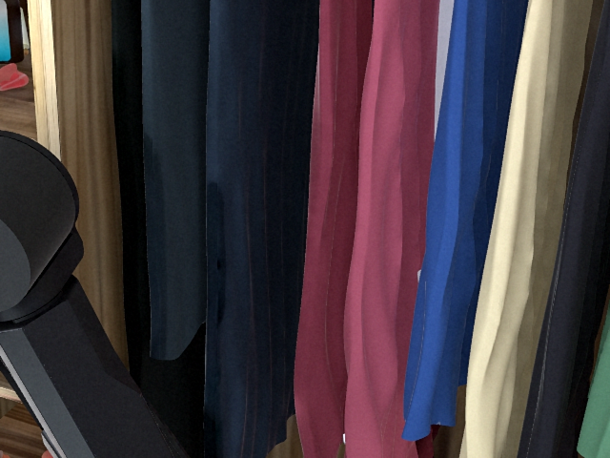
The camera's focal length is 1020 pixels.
> Of the translucent red wedge near [19, 79] and the spot at [39, 413], which has the smaller depth?
The spot at [39, 413].
> ok so the spot at [251, 2] and the spot at [80, 247], which one is further away from the camera in this shot
The spot at [251, 2].
> What's the as-the-crow-flies distance from the translucent red wedge near [19, 79] to the spot at [303, 181]?
1.4 ft.
> Please estimate how far the spot at [275, 25] lies from the spot at [80, 247].
1.8 ft.
> What distance separates the spot at [266, 5] from the camera?
4.3 ft.
> please estimate depth for the spot at [275, 25]
4.4 ft.
> How much distance separates the camera from the spot at [303, 181]?
5.1 ft.
